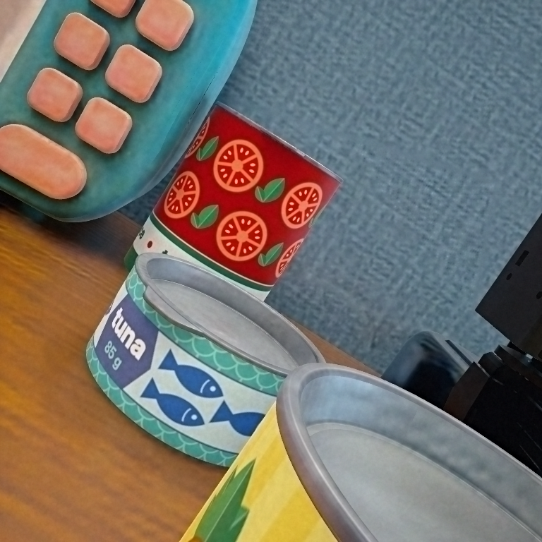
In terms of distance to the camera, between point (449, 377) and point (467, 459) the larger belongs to point (449, 377).
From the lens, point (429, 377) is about 11in away.
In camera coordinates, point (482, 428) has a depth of 7in.
